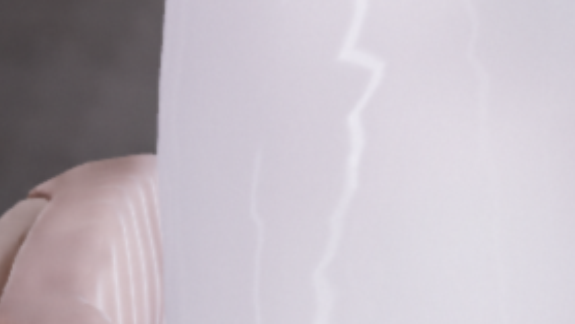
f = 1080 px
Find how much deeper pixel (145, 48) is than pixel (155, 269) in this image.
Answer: Something like 7.0 cm.
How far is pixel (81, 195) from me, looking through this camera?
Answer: Maybe 11.9 cm.
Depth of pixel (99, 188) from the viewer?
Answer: 12.0 cm, roughly.
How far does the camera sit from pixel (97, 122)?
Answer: Its depth is about 20.4 cm.
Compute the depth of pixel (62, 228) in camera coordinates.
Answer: 11.0 cm or so.
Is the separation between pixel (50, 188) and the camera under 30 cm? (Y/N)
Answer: Y
